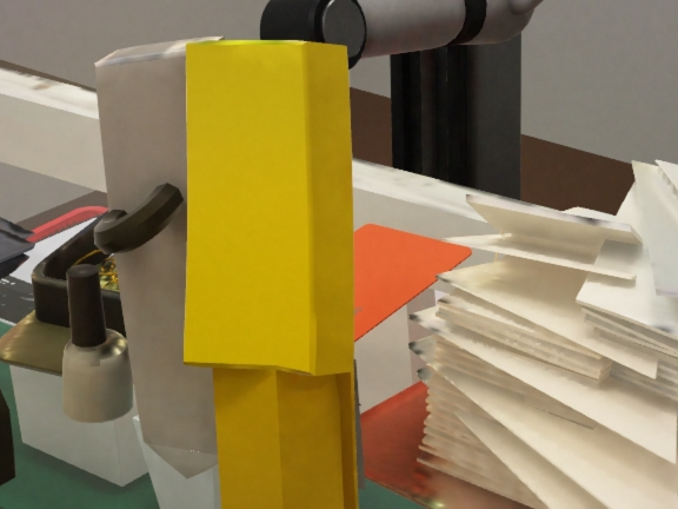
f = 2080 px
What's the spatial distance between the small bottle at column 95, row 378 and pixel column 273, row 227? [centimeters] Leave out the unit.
18.1
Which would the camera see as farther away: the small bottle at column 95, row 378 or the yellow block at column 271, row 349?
small bottle
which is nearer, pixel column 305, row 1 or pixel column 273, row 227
pixel column 273, row 227
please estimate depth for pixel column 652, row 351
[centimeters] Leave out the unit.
82.8
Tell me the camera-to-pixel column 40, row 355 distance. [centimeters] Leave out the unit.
101.6
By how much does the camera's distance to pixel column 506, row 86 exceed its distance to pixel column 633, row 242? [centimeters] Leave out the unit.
127.6
